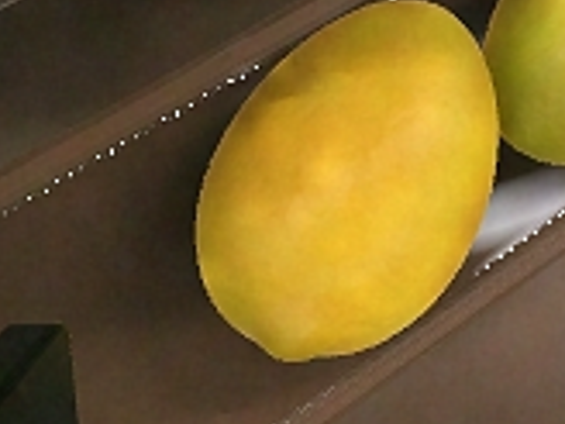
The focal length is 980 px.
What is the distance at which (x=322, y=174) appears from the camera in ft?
0.575

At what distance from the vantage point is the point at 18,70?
0.757ft

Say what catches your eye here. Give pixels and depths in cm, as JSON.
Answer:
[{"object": "yellow lemon", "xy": [356, 236], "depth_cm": 17.4}]

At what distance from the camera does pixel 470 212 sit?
187 millimetres

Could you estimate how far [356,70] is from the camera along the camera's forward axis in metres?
0.182

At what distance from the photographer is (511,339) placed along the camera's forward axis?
0.236 meters

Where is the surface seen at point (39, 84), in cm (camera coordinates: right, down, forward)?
(-5.4, -2.9, 23.1)

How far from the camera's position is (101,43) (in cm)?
23.4

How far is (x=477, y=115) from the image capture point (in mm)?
187

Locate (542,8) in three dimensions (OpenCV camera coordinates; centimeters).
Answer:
(5.4, -4.2, 19.7)

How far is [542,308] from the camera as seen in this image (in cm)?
23.8
